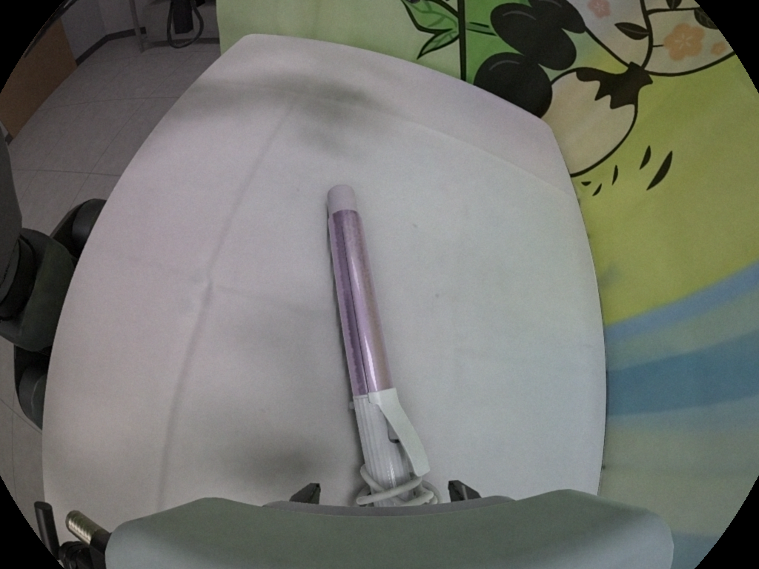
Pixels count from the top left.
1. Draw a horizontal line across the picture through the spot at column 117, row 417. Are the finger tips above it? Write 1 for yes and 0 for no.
0
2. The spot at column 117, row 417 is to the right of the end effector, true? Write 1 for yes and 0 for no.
0
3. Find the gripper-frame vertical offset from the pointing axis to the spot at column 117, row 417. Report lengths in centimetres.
down 1.4cm
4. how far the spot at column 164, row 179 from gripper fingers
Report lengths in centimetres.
about 31.9cm
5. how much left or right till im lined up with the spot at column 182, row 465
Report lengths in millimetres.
left 151mm
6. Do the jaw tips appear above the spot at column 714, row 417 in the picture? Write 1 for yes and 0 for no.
0
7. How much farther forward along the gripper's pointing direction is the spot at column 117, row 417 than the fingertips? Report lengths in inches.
about 1.3in
